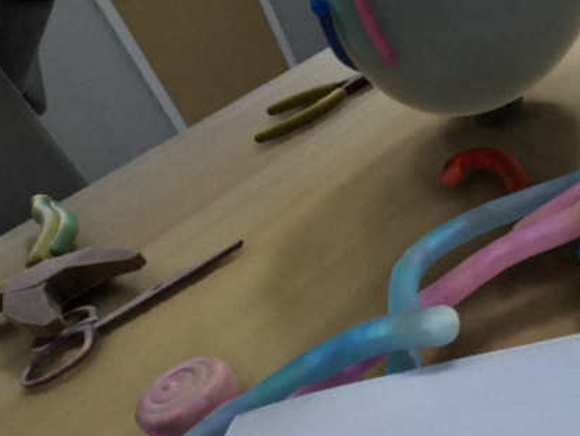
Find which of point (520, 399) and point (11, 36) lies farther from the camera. Point (11, 36)
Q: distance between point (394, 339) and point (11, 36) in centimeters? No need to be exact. 63 centimeters
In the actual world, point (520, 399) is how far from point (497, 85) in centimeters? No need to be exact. 14 centimeters
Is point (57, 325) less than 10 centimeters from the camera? No
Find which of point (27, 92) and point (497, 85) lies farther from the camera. Point (27, 92)
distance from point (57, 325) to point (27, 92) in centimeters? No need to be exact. 62 centimeters
